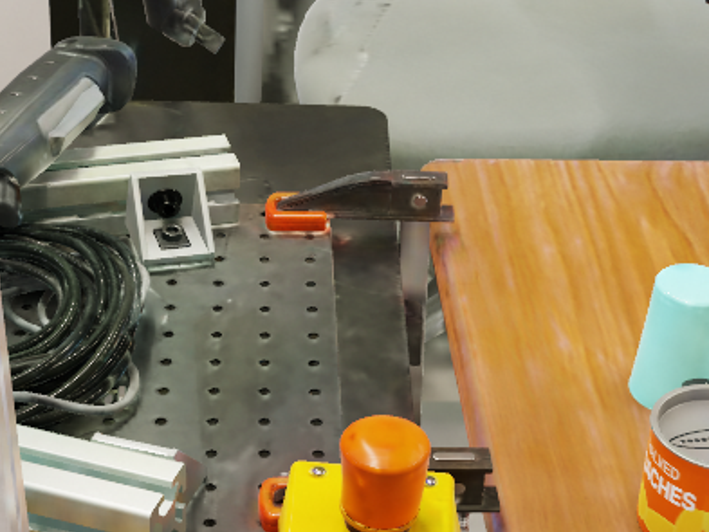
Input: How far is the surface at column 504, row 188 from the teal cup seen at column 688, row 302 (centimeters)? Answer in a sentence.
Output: The distance from the surface at column 504, row 188 to the teal cup seen at column 688, row 302 is 24.7 cm.
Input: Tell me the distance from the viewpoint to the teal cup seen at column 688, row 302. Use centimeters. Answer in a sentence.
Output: Measured from the camera, the teal cup seen at column 688, row 302 is 88.5 cm away.
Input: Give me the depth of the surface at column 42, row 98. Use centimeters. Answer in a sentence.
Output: Looking through the camera, the surface at column 42, row 98 is about 100.6 cm away.
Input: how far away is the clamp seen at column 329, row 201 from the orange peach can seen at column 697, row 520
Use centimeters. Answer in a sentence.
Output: The distance from the orange peach can seen at column 697, row 520 to the clamp seen at column 329, row 201 is 32.9 cm.
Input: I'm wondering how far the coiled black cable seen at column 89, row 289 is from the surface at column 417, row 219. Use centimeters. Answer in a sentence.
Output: distance from the surface at column 417, row 219 to the coiled black cable seen at column 89, row 289 is roughly 21.7 cm
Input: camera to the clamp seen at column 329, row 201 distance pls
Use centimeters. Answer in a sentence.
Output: The picture puts the clamp seen at column 329, row 201 at a depth of 104.5 cm.
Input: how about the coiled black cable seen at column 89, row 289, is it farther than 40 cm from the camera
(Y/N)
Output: Y.
